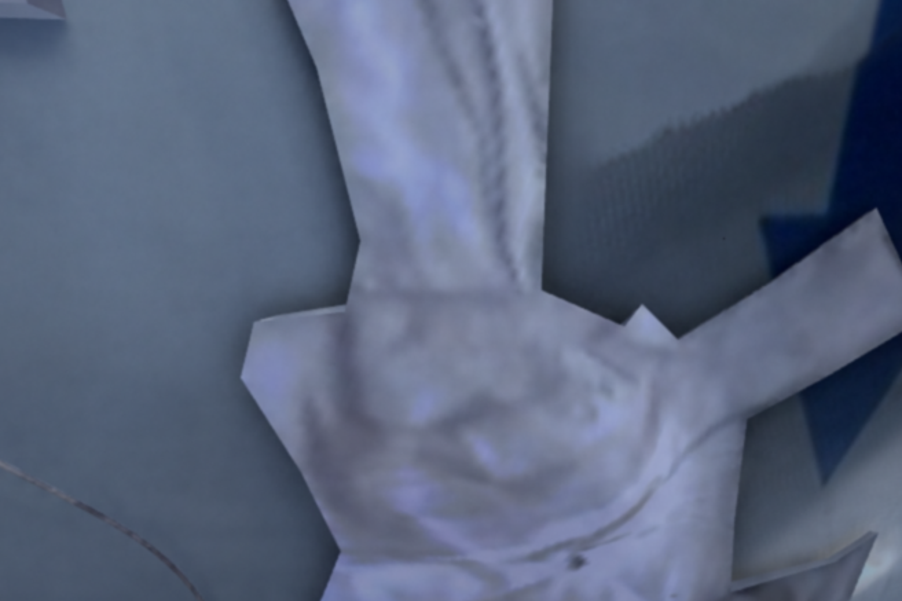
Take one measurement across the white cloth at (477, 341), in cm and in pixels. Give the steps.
Physical span ≈ 14.8 cm
Opposite edges: (249, 341), (885, 341)
Span in pixels = 885 - 249 = 636 px
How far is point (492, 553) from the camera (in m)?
0.107
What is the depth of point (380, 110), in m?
0.088
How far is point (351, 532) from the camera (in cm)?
10.6
